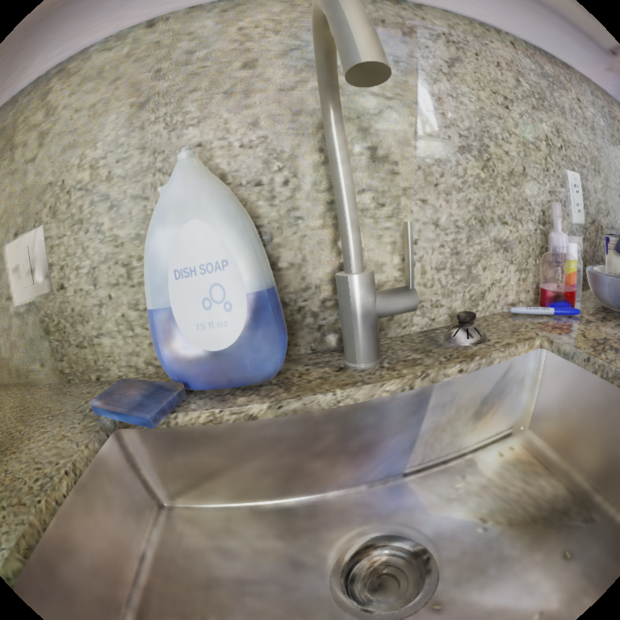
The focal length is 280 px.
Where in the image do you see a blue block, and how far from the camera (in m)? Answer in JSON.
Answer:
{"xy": [123, 408], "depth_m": 0.238}

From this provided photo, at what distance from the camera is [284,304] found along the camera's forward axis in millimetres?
360

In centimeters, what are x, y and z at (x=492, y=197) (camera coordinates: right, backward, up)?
(28.6, -35.4, 17.7)

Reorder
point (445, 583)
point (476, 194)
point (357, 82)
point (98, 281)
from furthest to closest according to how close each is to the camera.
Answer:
1. point (476, 194)
2. point (98, 281)
3. point (445, 583)
4. point (357, 82)

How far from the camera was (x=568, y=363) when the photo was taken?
0.815 ft

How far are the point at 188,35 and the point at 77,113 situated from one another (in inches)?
8.15

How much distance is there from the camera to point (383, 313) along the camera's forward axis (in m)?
0.307

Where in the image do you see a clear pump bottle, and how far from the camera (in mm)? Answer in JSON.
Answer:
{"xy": [559, 282], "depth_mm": 331}

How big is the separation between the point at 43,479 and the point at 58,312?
0.283 m

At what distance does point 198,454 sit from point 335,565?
20.1 centimetres

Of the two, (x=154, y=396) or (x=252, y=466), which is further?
(x=252, y=466)

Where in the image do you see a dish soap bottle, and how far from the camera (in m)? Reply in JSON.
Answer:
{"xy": [214, 249], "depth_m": 0.263}

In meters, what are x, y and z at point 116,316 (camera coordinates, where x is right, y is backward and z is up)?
(-0.276, -0.336, -0.010)

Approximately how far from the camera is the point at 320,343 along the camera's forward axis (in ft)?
1.238

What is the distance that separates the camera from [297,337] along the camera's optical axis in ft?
1.219

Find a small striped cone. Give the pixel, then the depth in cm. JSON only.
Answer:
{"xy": [471, 330], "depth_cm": 32.3}

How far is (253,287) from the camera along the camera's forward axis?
280mm

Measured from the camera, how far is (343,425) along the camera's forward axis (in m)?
0.290

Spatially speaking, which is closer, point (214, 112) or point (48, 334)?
point (214, 112)

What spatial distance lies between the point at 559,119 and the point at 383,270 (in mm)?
553

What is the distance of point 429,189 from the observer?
1.126ft
